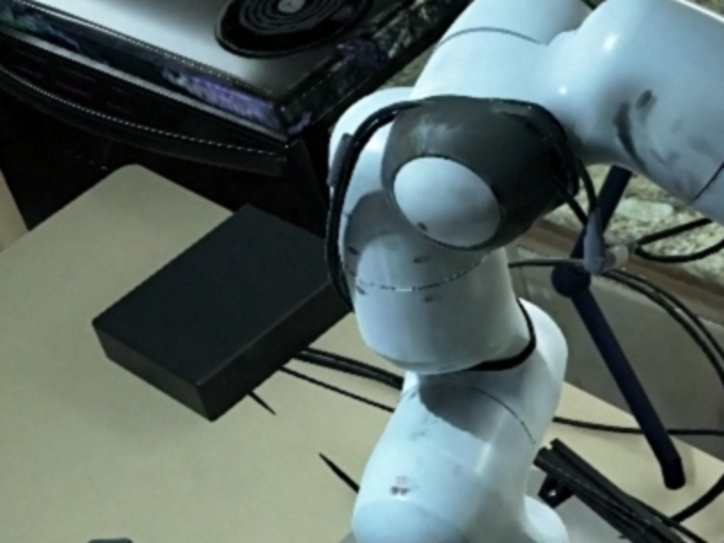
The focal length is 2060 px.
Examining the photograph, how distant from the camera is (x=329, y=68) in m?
2.414

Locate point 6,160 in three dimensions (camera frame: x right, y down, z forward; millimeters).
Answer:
(-519, -162, 3029)

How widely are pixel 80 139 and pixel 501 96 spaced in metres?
1.649

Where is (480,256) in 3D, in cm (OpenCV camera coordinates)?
(7.8, -1.0, 136.8)

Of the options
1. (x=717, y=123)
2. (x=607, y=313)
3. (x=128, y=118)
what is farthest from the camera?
(x=128, y=118)

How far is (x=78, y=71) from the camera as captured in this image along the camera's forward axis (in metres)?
2.670

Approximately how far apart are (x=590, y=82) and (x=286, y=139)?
4.055 feet

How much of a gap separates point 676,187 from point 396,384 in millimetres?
969

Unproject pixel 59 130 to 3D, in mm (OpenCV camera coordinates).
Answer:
(-412, -192, 2828)

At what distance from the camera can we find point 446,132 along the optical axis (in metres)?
1.203

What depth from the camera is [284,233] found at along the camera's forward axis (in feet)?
7.631

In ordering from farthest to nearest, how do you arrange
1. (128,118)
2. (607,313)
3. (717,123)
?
(128,118), (607,313), (717,123)

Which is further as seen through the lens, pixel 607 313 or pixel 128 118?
pixel 128 118

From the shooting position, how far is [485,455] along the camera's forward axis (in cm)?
145.4

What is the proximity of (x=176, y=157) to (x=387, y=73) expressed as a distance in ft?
1.041

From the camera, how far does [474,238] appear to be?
1.233 metres

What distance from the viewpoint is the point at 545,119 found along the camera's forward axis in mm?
1199

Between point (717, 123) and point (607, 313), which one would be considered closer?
point (717, 123)

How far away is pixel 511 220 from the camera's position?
1.219m

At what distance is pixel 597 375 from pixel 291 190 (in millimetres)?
423

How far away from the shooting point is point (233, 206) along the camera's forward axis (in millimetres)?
2592

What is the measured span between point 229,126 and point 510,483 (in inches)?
42.79
